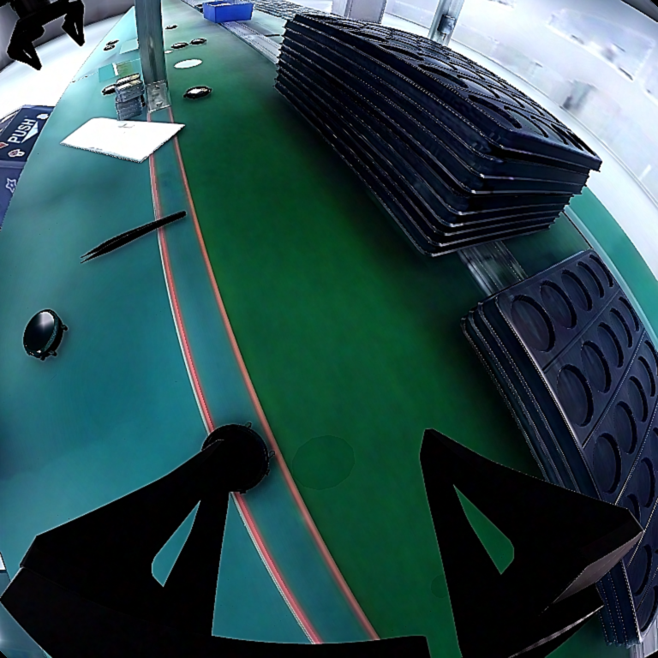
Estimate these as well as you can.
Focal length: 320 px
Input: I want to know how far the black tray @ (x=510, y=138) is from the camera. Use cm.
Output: 17.6 cm
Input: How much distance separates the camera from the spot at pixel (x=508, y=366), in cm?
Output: 21.3 cm
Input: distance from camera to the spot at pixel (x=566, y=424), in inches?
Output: 6.9 in
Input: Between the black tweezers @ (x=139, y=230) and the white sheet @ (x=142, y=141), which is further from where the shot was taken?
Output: the white sheet
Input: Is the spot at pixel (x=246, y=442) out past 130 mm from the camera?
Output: yes
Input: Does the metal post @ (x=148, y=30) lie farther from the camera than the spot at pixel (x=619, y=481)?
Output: yes
